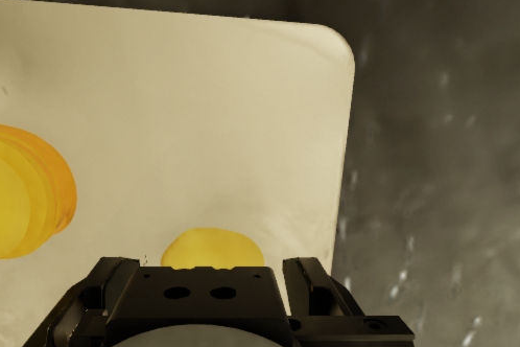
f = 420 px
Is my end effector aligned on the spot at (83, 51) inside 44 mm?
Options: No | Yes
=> No
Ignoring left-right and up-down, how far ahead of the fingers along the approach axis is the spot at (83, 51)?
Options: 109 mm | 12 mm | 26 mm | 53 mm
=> 12 mm
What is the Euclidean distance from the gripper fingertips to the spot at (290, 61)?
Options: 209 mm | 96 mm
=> 96 mm
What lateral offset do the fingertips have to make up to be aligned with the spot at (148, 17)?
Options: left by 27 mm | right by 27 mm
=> left by 27 mm
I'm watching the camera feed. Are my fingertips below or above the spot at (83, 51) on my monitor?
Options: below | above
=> below
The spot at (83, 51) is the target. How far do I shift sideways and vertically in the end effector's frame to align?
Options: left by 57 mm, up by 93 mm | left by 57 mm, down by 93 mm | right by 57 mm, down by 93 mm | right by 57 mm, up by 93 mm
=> left by 57 mm, up by 93 mm
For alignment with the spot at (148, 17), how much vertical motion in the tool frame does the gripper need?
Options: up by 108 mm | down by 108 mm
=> up by 108 mm
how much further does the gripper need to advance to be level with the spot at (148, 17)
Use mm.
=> 12 mm.
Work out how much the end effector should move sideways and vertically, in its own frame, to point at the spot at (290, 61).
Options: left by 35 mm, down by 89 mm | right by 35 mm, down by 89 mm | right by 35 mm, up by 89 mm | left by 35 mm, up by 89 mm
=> right by 35 mm, up by 89 mm
